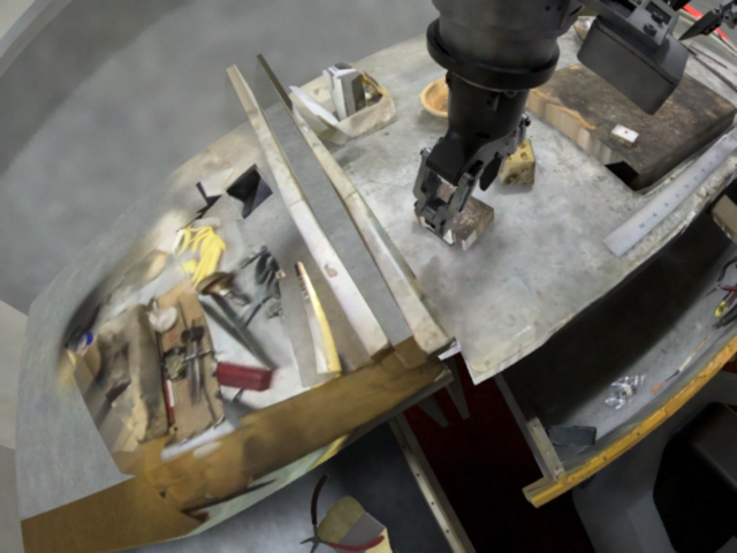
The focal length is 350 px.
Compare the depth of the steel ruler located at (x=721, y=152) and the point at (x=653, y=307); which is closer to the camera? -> steel ruler located at (x=721, y=152)
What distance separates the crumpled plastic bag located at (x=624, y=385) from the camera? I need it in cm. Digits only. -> 39.5
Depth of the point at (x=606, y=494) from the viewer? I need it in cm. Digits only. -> 51.1
